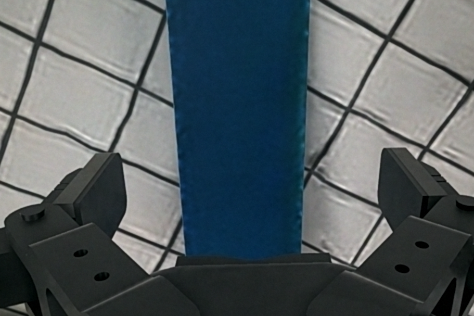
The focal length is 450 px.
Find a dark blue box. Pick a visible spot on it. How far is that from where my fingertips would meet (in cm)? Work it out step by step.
Where the fingertips would meet: at (252, 169), depth ≈ 15.5 cm
Dark blue box: at (256, 31), depth ≈ 16.8 cm
Forward = object depth − fingertip depth = 16.8 − 15.5 = 1.3 cm
Right of the fingertips ≈ 0.1 cm
Down from the fingertips ≈ -5.1 cm
Total distance = √(forward² + right² + down²) = √(1.3² + 0.1² + (-5.1)²) = 5.3 cm
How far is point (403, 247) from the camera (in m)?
0.081
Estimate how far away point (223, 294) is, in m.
0.078
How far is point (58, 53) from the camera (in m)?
0.203
